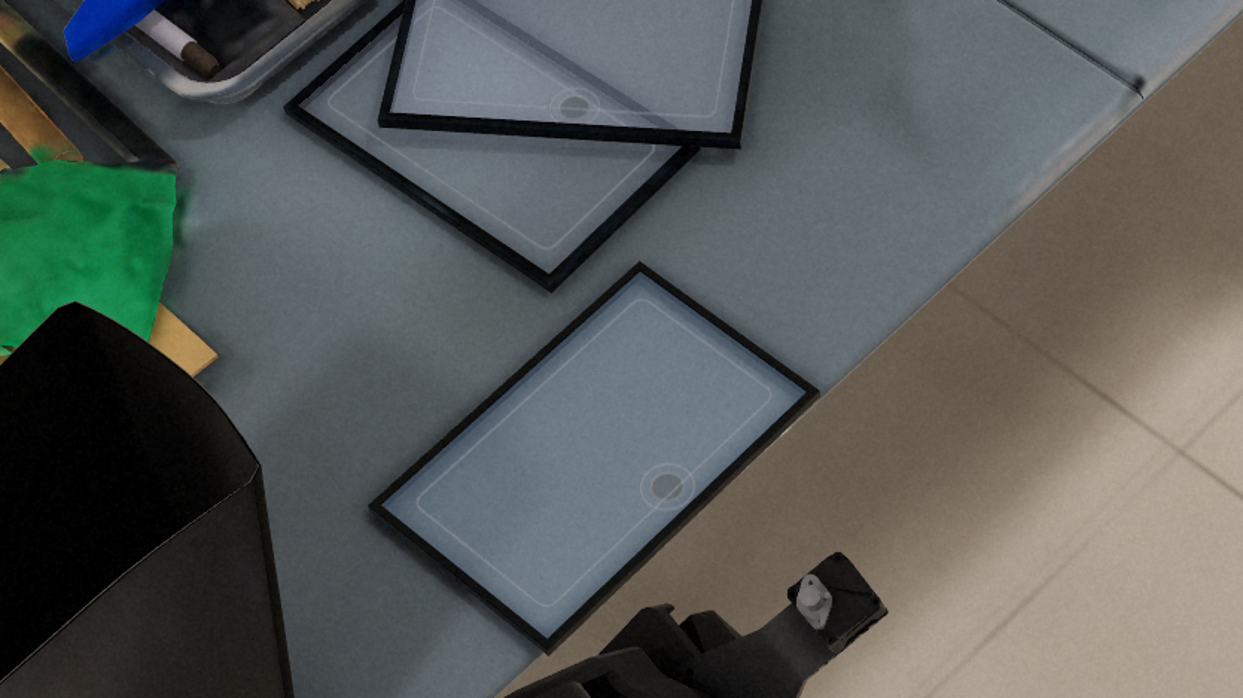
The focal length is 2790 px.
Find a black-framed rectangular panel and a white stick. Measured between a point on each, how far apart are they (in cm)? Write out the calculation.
Black-framed rectangular panel: at (611, 407), depth ≈ 169.0 cm
White stick: at (167, 31), depth ≈ 182.3 cm
Gap in the image plane ≈ 39.0 cm
Depth gap = 182.3 − 169.0 = 13.3 cm
Straight-line distance = √(gap in the image plane² + depth gap²) = √(39.0² + 13.3²) = 41.2 cm
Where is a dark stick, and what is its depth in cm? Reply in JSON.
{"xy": [64, 72], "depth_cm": 182.9}
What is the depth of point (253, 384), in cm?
172.3
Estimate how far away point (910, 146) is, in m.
1.789
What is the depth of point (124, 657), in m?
1.317
